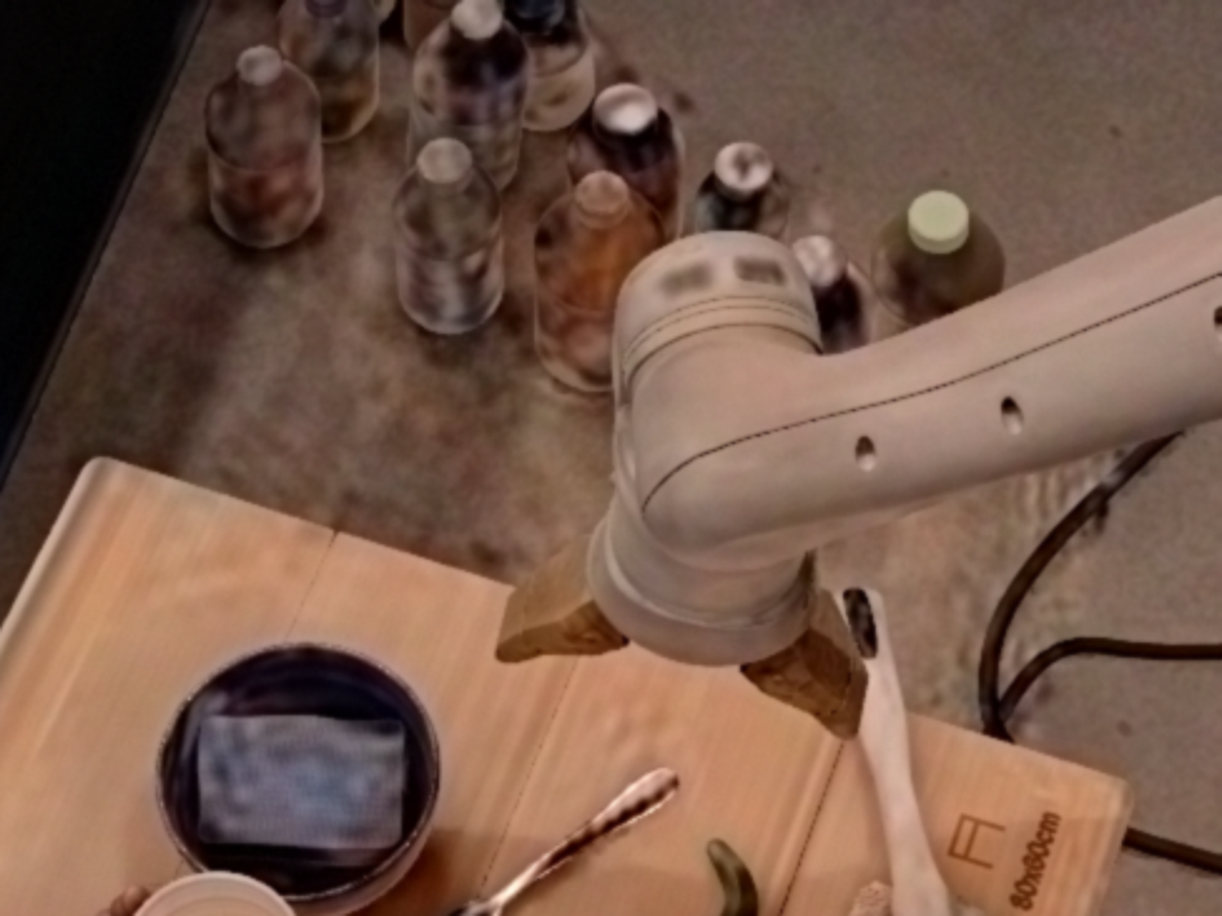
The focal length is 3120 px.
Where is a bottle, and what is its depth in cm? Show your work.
Pixel: (259, 184)
Edges: (206, 148), (320, 145)
Apparent size = sqrt((320 - 206)^2 + (148 - 145)^2) = 114 px
Real size: about 8.3 cm
Distance = focal length * real size / apparent size = 3120 * 8.3 / 114 = 227.2 cm
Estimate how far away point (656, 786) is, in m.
1.610
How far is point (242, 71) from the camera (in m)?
2.209
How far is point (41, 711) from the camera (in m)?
1.658
